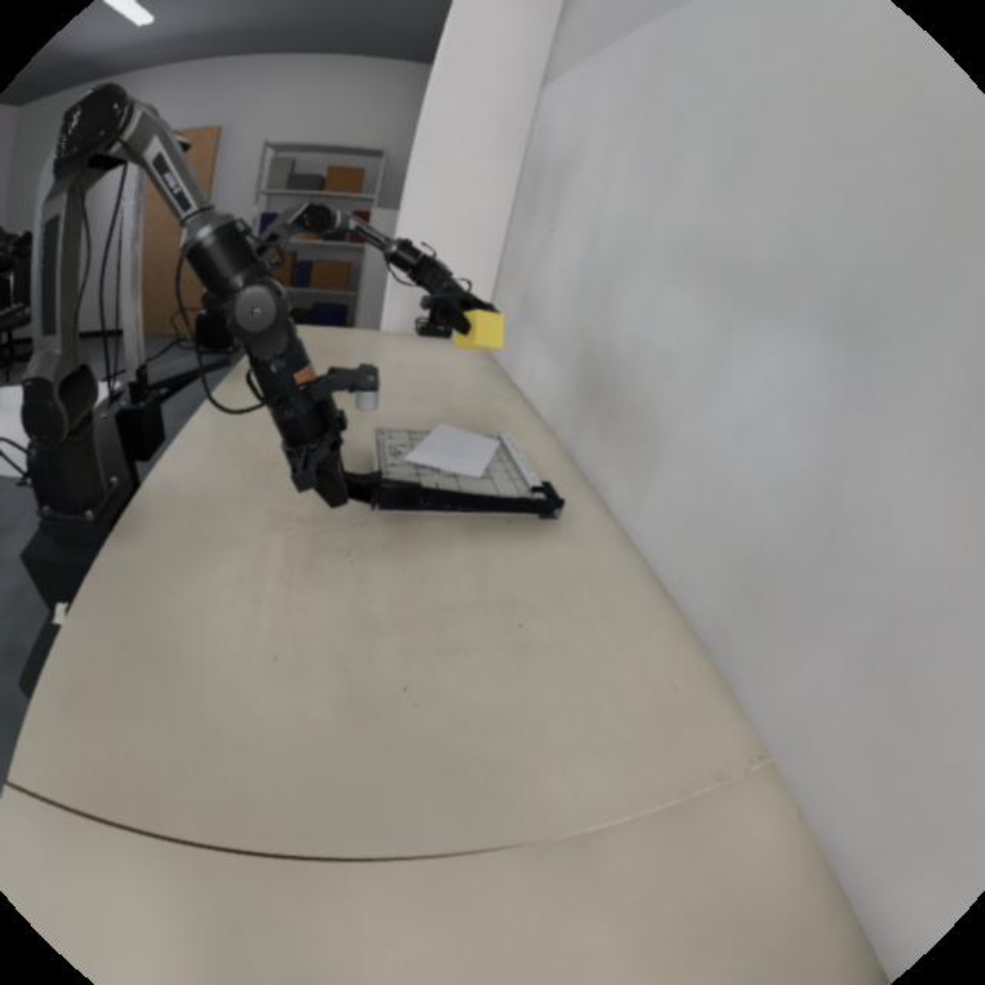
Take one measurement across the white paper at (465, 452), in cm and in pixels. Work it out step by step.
True span ≈ 10.4 cm
Opposite edges: (421, 441), (490, 459)
Span in pixels = √((490 - 421)² + (459 - 441)²) = 71 px
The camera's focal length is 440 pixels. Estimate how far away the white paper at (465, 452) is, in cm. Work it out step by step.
Depth = focal length · true span / span in pixels = 440 · 10.4 / 71 = 64.5 cm
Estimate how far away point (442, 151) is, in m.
1.03
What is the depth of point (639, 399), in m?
0.59
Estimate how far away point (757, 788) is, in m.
0.29
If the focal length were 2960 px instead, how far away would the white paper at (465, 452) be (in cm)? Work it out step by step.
Depth = focal length · true span / span in pixels = 2960 · 10.4 / 71 = 433.6 cm
